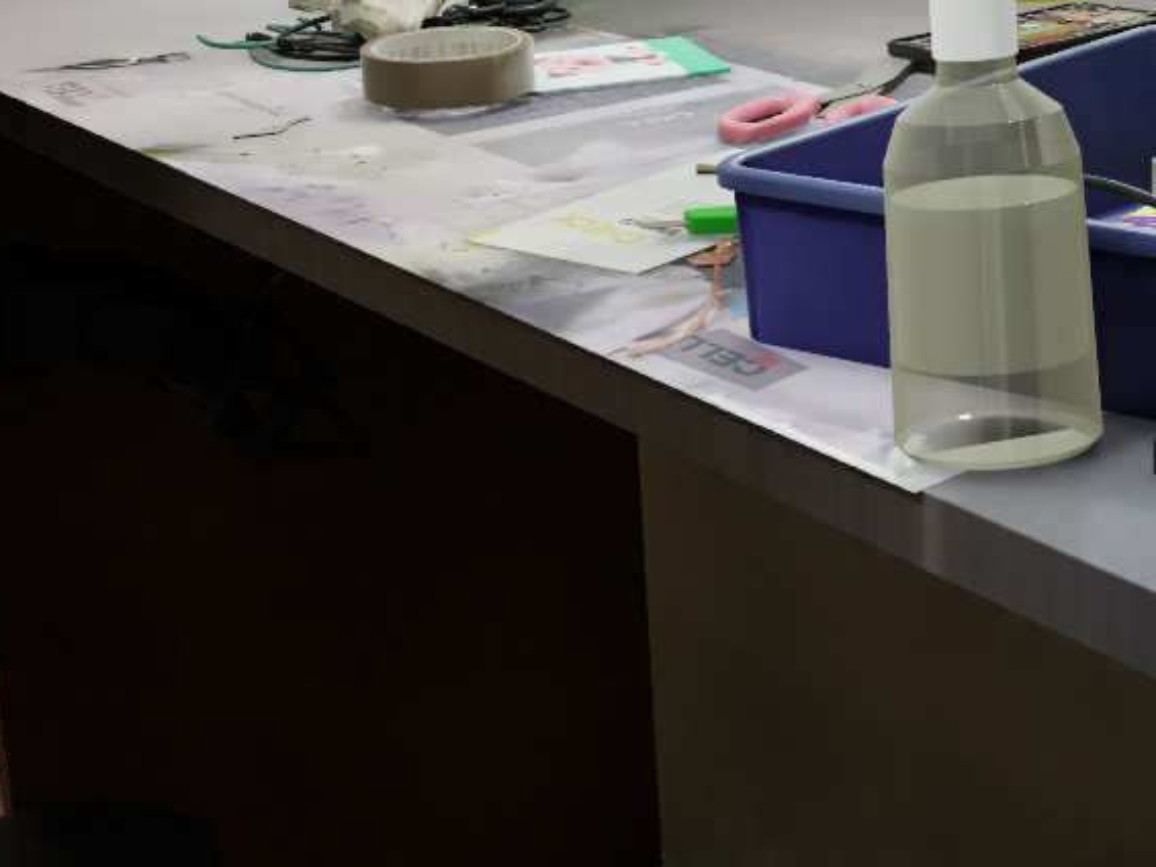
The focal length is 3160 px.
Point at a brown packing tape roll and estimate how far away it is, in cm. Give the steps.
Pixel: (395, 82)
Edges: (362, 73), (533, 62)
Size in the image = sqrt((533 - 362)^2 + (73 - 62)^2) = 171 px
Physical size: about 9.2 cm
Distance from the camera = focal length * physical size / size in the image = 3160 * 9.2 / 171 = 170.0 cm
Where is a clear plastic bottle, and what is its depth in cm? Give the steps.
Pixel: (1009, 395)
Edges: (970, 61), (1001, 470)
Size in the image = sqrt((1001 - 970)^2 + (470 - 61)^2) = 410 px
Physical size: about 13.8 cm
Distance from the camera = focal length * physical size / size in the image = 3160 * 13.8 / 410 = 106.4 cm
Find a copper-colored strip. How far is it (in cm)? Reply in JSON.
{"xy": [700, 262], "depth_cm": 135.3}
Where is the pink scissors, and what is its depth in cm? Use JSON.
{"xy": [864, 95], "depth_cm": 163.7}
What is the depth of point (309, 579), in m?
2.33
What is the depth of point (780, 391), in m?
1.18
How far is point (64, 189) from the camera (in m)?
2.16
